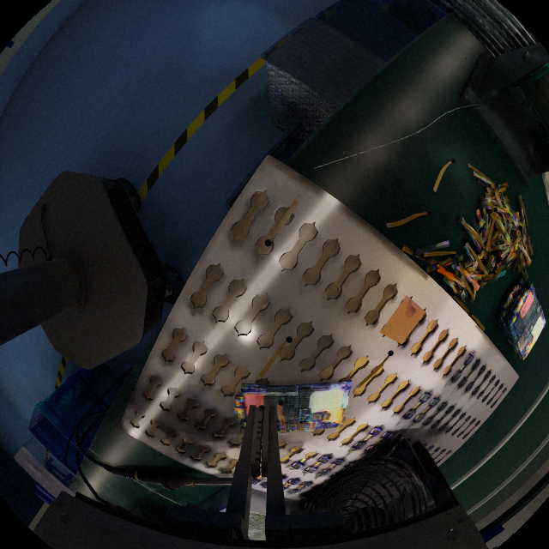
Operator: The soldering iron at pixel (169, 477) to the work board at pixel (238, 288), how far?
Robot: Approximately 20.7 centimeters.
Operator: For my depth test, please say which of the work board at pixel (238, 288) and the soldering iron at pixel (169, 477) is the farther object.
Robot: the soldering iron
Operator: What distance is the point at (483, 224) from the camera at?
Robot: It's about 12.6 centimeters away.
